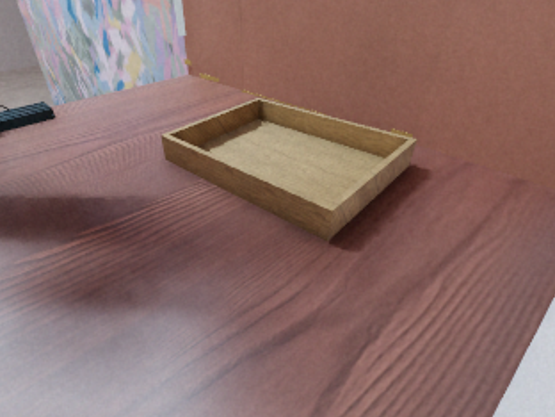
The depth gap between pixel (x=152, y=248) and the farther pixel (x=475, y=45) is 11.9 centimetres.
The actual distance between the box @ (x=310, y=173) and pixel (x=522, y=57) is close to 26.7 centimetres.
The distance from the camera to pixel (x=522, y=57) is 41.8 centimetres.
In this image, the depth of the box @ (x=310, y=173) is roughly 44.9 centimetres.
